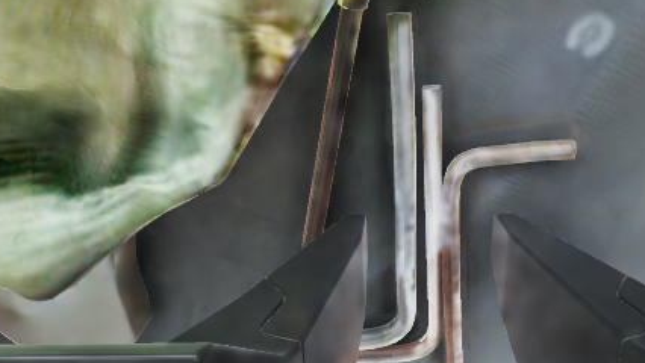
**Question:** What's the range from the camera to the thin hex key at (432, 189)?
**Answer:** Approximately 10.6 centimetres

**Question:** What's the range from the camera to the thin reddish-brown rod at (329, 139)?
**Answer:** Approximately 10.4 centimetres

**Question:** What's the range from the camera to the spot at pixel (476, 244)?
**Answer:** Approximately 11.4 centimetres

**Question:** What's the range from the camera to the spot at pixel (352, 148)?
**Answer:** Approximately 11.0 centimetres

**Question:** What's the range from the camera to the spot at pixel (14, 276)?
**Answer:** Approximately 7.5 centimetres

**Question:** What's the range from the camera to the spot at pixel (333, 61)?
**Answer:** Approximately 9.8 centimetres

**Question:** What's the camera depth reading for the spot at pixel (106, 204)?
**Answer:** Approximately 7.9 centimetres

**Question:** the depth at the spot at pixel (24, 165)?
**Answer:** Approximately 8.0 centimetres

